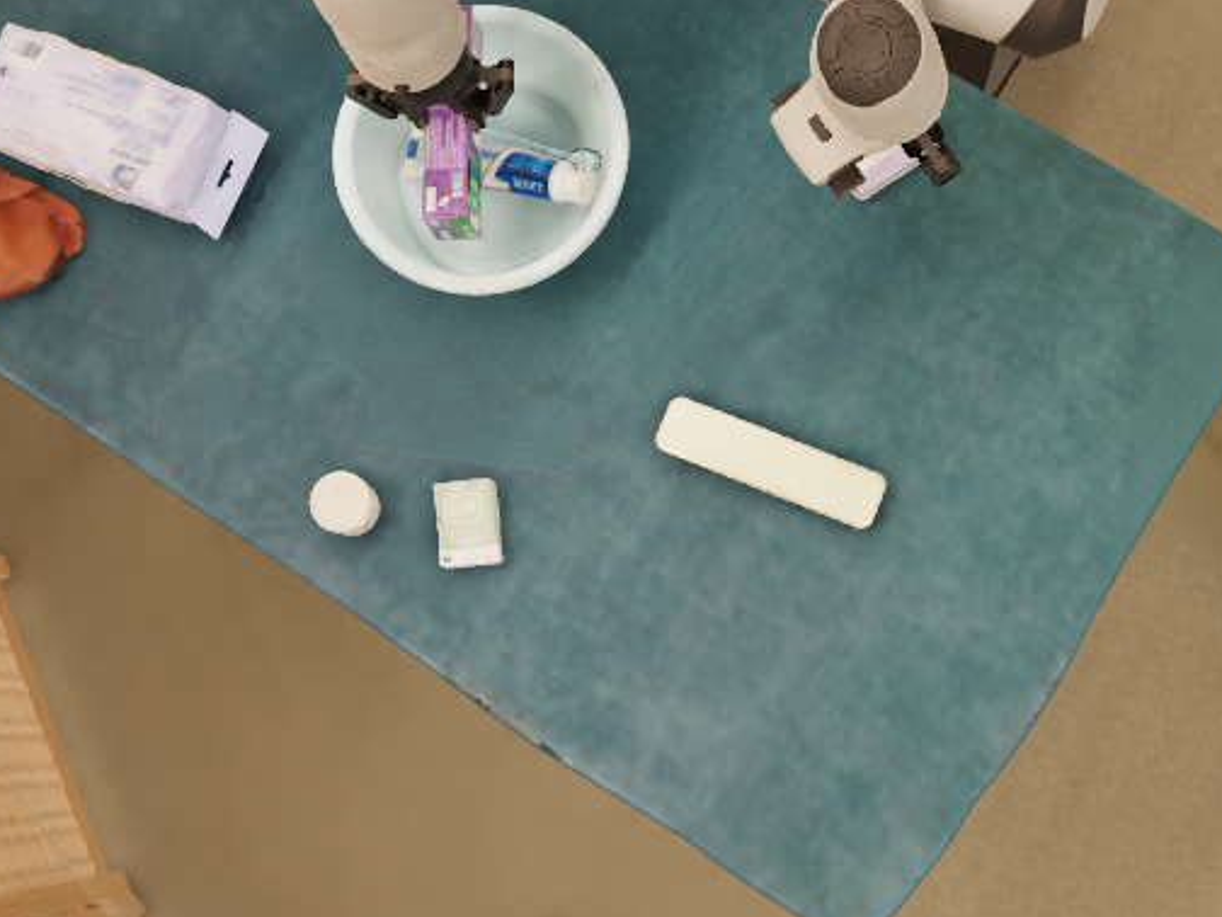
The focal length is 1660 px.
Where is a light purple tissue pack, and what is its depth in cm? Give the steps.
Pixel: (139, 115)
Edges: (89, 188), (139, 68)
Size in pixels = √((139 − 89)² + (188 − 68)²) = 130 px
Physical size ≈ 11.6 cm
Depth = focal length × physical size / size in pixels = 1660 × 11.6 / 130 = 148.1 cm
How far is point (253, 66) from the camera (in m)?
1.548
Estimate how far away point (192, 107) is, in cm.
147.1
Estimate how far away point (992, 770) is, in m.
1.395
